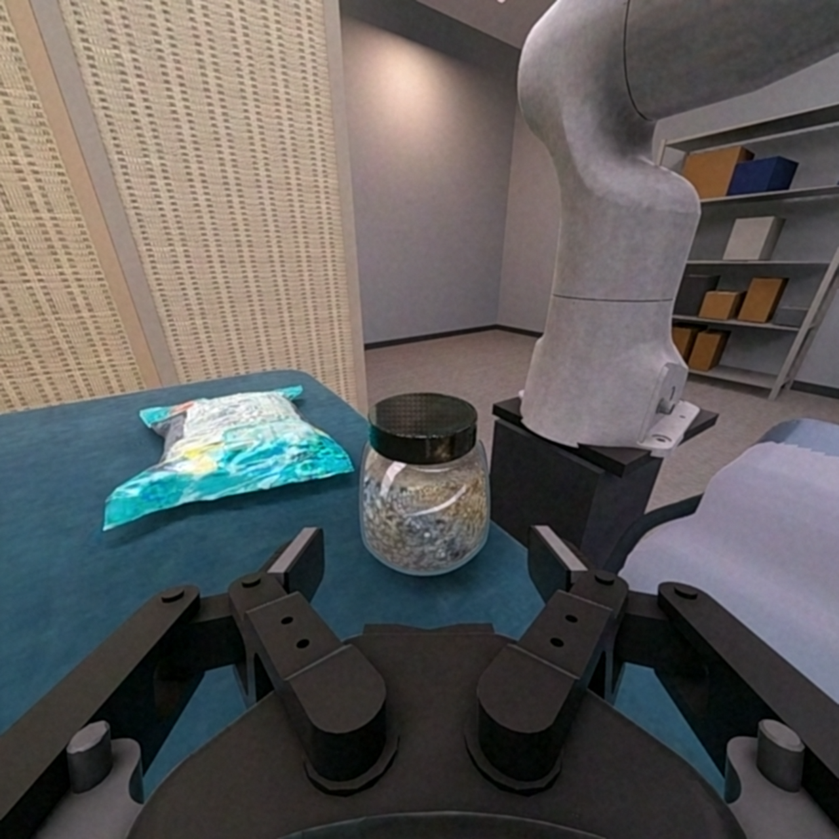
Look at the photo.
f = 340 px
Getting the fingertips onto the teal plastic snack bag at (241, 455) requires moving fifteen centimetres to the left, one centimetre up and fourteen centimetres forward.
To line up on the point at (620, 107), the camera view shows the gripper should go up.
Lining my fingers up with the point at (837, 46) takes a sideways move of twenty-four centimetres to the right.
Looking down the gripper's axis, the fingertips are behind the point at (620, 107) by fifteen centimetres.
Along the camera's viewing axis, the point at (837, 46) is twenty centimetres out.
To aim directly at the point at (837, 46), the end effector must shift, in its own camera frame, up.
